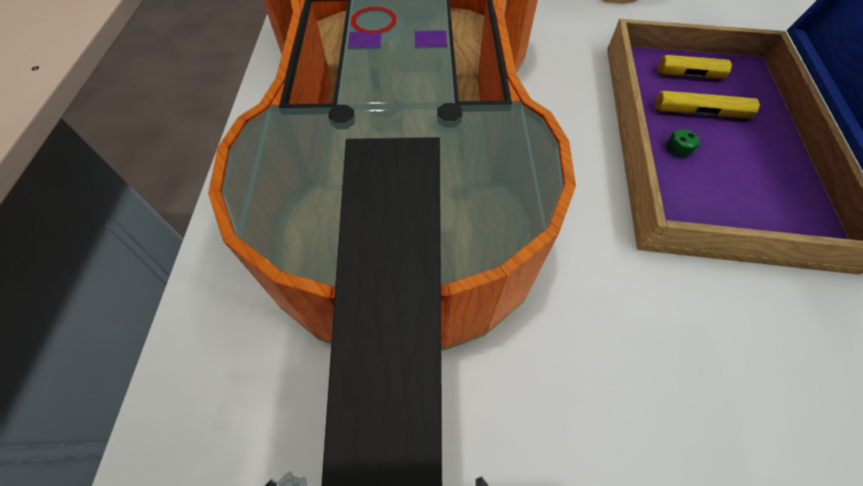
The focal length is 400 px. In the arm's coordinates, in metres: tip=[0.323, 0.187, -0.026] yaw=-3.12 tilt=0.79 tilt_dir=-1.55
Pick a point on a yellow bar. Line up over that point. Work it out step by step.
Yellow bar: pixel (665, 63)
Spot straight below the gripper: below the picture
Offset right in the picture ~ 0.166 m
Offset up in the picture ~ 0.223 m
Picture right, in the arm's axes = (cos(yaw), sin(yaw)) = (cos(-3.12), sin(-3.12)) = (-1.000, -0.022)
Picture up, in the arm's axes = (-sin(yaw), cos(yaw)) = (0.022, -1.000)
Move = offset right * picture right + offset up * picture up = 0.166 * (-1.000, -0.022) + 0.223 * (0.022, -1.000) = (-0.161, -0.227) m
Target = tip + move = (0.323, 0.187) + (-0.161, -0.227) = (0.162, -0.040) m
Length of the move = sqrt((-0.161)**2 + (-0.227)**2) = 0.278 m
Lined up before moving (within 0.02 m)? 0.278 >= 0.02, so no
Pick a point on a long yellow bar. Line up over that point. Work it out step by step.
Long yellow bar: pixel (723, 105)
Spot straight below the gripper: below the picture
Offset right in the picture ~ 0.187 m
Offset up in the picture ~ 0.184 m
Picture right, in the arm's axes = (cos(yaw), sin(yaw)) = (cos(-3.12), sin(-3.12)) = (-1.000, -0.022)
Picture up, in the arm's axes = (-sin(yaw), cos(yaw)) = (0.022, -1.000)
Move = offset right * picture right + offset up * picture up = 0.187 * (-1.000, -0.022) + 0.184 * (0.022, -1.000) = (-0.183, -0.188) m
Target = tip + move = (0.323, 0.187) + (-0.183, -0.188) = (0.140, -0.001) m
Length of the move = sqrt((-0.183)**2 + (-0.188)**2) = 0.262 m
Lined up before moving (within 0.02 m)? 0.262 >= 0.02, so no
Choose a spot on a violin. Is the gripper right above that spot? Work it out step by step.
Violin: pixel (400, 224)
Spot straight below the gripper: below the picture
Offset right in the picture ~ 0.006 m
Offset up in the picture ~ 0.074 m
Picture right, in the arm's axes = (cos(yaw), sin(yaw)) = (cos(-3.12), sin(-3.12)) = (-1.000, -0.022)
Picture up, in the arm's axes = (-sin(yaw), cos(yaw)) = (0.022, -1.000)
Move = offset right * picture right + offset up * picture up = 0.006 * (-1.000, -0.022) + 0.074 * (0.022, -1.000) = (-0.004, -0.074) m
Target = tip + move = (0.323, 0.187) + (-0.004, -0.074) = (0.319, 0.113) m
Length of the move = sqrt((-0.004)**2 + (-0.074)**2) = 0.074 m
Lined up (within 0.02 m)? 0.074 >= 0.02, so no
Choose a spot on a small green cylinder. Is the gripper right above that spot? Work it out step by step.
Small green cylinder: pixel (680, 142)
Spot straight below the gripper: below the picture
Offset right in the picture ~ 0.152 m
Offset up in the picture ~ 0.157 m
Picture right, in the arm's axes = (cos(yaw), sin(yaw)) = (cos(-3.12), sin(-3.12)) = (-1.000, -0.022)
Picture up, in the arm's axes = (-sin(yaw), cos(yaw)) = (0.022, -1.000)
Move = offset right * picture right + offset up * picture up = 0.152 * (-1.000, -0.022) + 0.157 * (0.022, -1.000) = (-0.149, -0.160) m
Target = tip + move = (0.323, 0.187) + (-0.149, -0.160) = (0.174, 0.027) m
Length of the move = sqrt((-0.149)**2 + (-0.160)**2) = 0.219 m
Lined up (within 0.02 m)? 0.219 >= 0.02, so no
